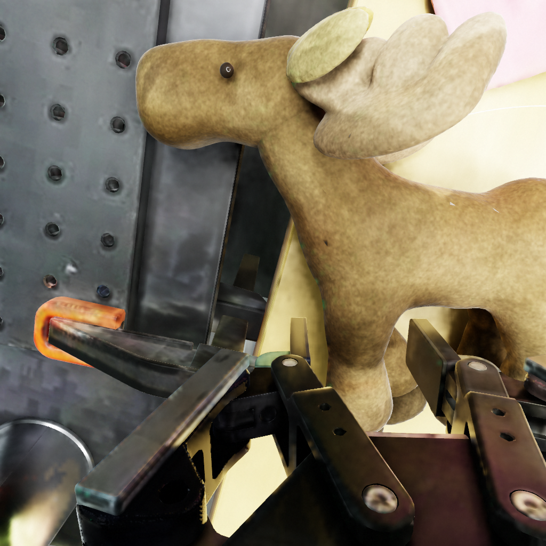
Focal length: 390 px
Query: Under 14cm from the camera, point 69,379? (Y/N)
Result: N.
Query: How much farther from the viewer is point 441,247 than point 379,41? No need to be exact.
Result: 2cm.
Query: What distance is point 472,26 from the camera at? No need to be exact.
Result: 9cm.
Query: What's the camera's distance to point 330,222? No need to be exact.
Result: 13cm.
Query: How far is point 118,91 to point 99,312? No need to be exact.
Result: 10cm.
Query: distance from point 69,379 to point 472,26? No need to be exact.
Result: 23cm.
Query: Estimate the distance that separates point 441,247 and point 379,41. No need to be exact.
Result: 7cm.
